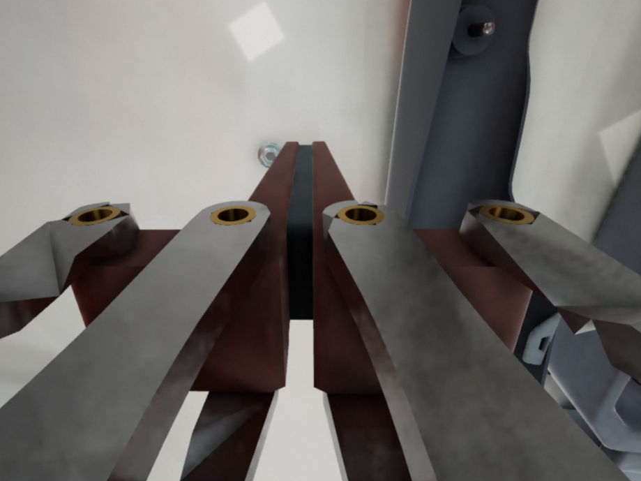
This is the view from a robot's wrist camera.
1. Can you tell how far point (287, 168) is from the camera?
Roughly 7.8 cm
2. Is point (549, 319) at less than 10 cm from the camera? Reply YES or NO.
NO
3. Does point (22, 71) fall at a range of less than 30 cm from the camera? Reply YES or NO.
YES
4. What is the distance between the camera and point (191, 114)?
Roughly 15.7 cm
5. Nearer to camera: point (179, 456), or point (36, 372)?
Point (36, 372)
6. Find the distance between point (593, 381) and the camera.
Roughly 20.0 cm
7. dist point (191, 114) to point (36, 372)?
Roughly 18.8 cm
